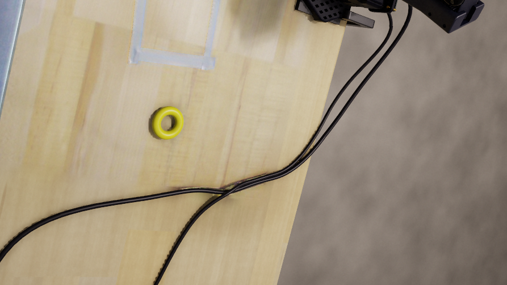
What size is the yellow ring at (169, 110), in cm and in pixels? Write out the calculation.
True size ≈ 4.0 cm
Edge pixels: (155, 135), (179, 110)
Size in pixels = √((179 - 155)² + (135 - 110)²) = 35 px
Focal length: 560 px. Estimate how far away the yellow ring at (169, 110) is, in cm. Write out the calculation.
Depth = focal length × true size / size in pixels = 560 × 4.0 / 35 = 64.0 cm
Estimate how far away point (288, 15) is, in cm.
74.1
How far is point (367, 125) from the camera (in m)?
2.02
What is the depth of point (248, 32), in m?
0.71
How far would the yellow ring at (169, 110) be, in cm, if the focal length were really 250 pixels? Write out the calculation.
Depth = focal length × true size / size in pixels = 250 × 4.0 / 35 = 28.6 cm
